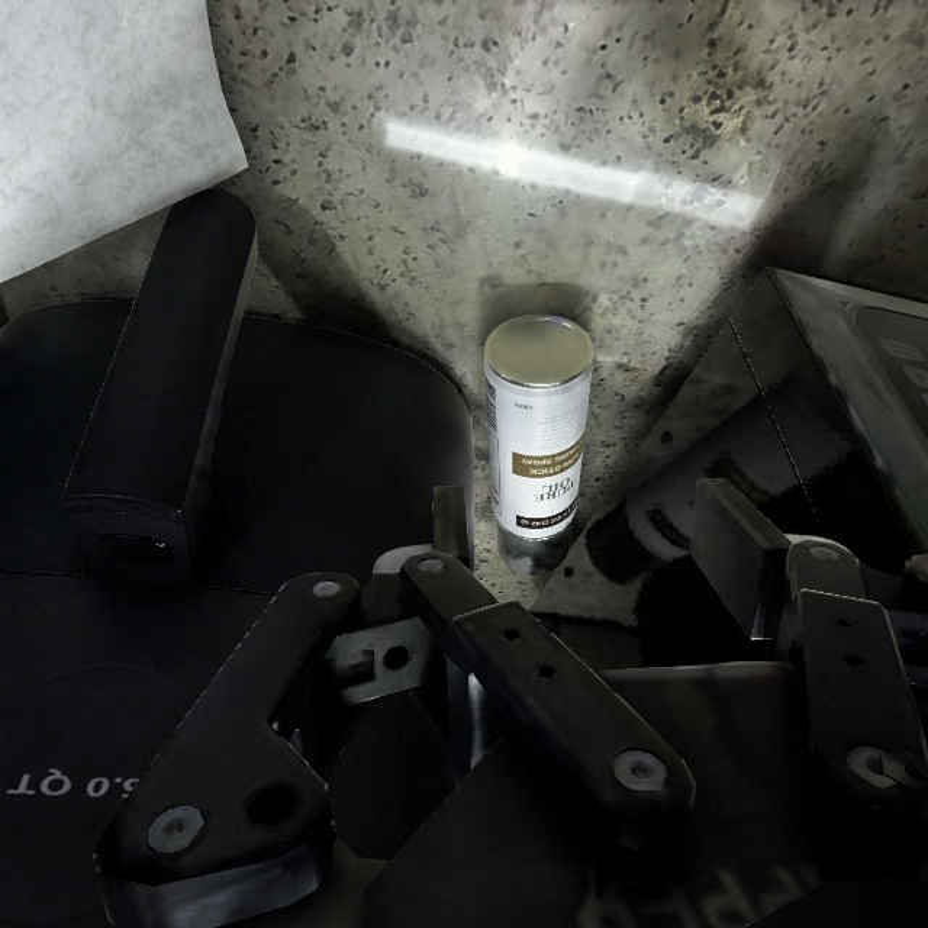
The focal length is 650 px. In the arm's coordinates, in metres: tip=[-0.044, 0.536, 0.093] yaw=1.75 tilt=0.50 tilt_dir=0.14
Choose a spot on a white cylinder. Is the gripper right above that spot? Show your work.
White cylinder: at (521, 406)
Spot straight below the gripper: (527, 191)
Offset right in the image ≈ -0.001 m
Offset up in the image ≈ -0.078 m
Image right, in the arm's axes = (cos(yaw), sin(yaw)) = (cos(1.75), sin(1.75)) = (-0.178, 0.984)
Image up, in the arm's axes = (-sin(yaw), cos(yaw)) = (-0.984, -0.178)
Move = offset right · image right + offset up · image up = -0.001 · (-0.178, 0.984) + (-0.078) · (-0.984, -0.178) = (0.077, 0.013) m
Target = tip + move = (-0.044, 0.536) + (0.077, 0.013) = (0.033, 0.549) m
Distance to move = √(0.077² + 0.013²) = 0.078 m
Lined up (within 0.02 m)? 0.078 ≥ 0.02, so no
